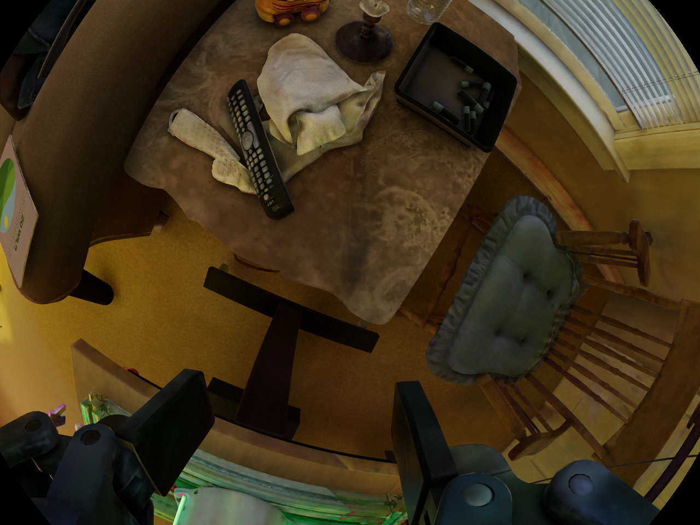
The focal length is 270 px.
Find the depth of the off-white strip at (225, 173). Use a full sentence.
The distance between the lens and the off-white strip at (225, 173) is 34.5 cm.
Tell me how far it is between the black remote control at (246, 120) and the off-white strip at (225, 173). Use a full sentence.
The segment joining the black remote control at (246, 120) and the off-white strip at (225, 173) has a length of 8.1 cm.
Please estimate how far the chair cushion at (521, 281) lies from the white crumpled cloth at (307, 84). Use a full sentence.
The direct distance between the chair cushion at (521, 281) and the white crumpled cloth at (307, 84) works out to 61.2 cm.
